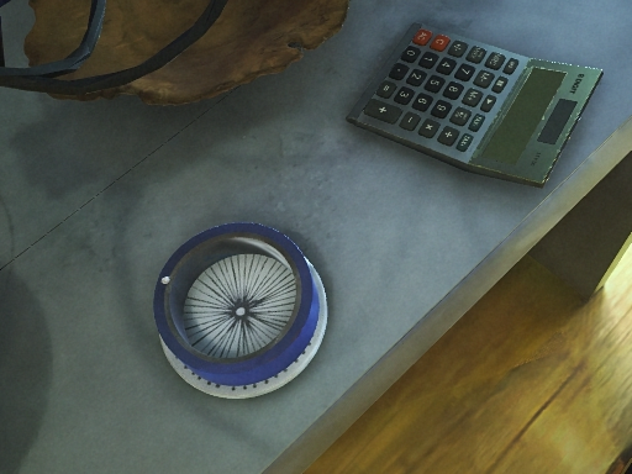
Query: Which one is closer to the lens, the desk calculator at pixel (432,78) or the blue tape roll at pixel (262,240), in this image?
Options: the desk calculator | the blue tape roll
Result: the blue tape roll
Query: Find the distance between pixel (325,293) and the camera.
Options: 41.9cm | 25.8cm
Result: 41.9cm
Query: Find the distance between pixel (148,251) and the camera.
Options: 23.1cm | 44.7cm
Result: 44.7cm
